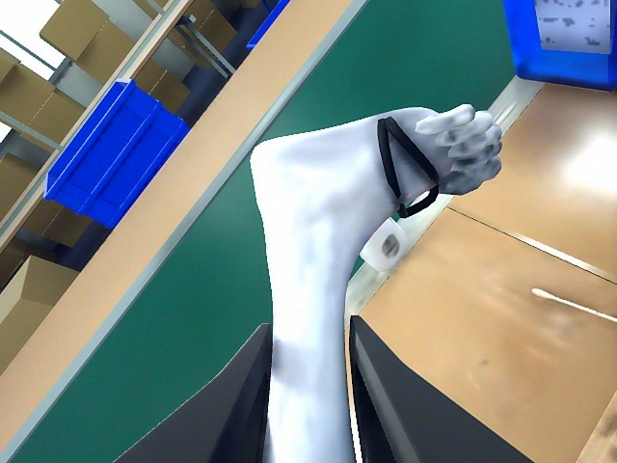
Question: Estimate the distance between the camera and the white cotton swab at column 537, row 290. Use a full sentence.
Answer: Measured from the camera, the white cotton swab at column 537, row 290 is 27.4 centimeters away.

Question: From the camera's point of view, which is nearer: the white toy leg at column 315, row 185 or the spot at pixel column 407, row 103? Use a full sentence.
Answer: Of the white toy leg at column 315, row 185 and the spot at pixel column 407, row 103, the lower depth value goes to the white toy leg at column 315, row 185.

Question: Distance of the spot at pixel column 512, row 230 from camera < 20 centimeters?
Answer: No.

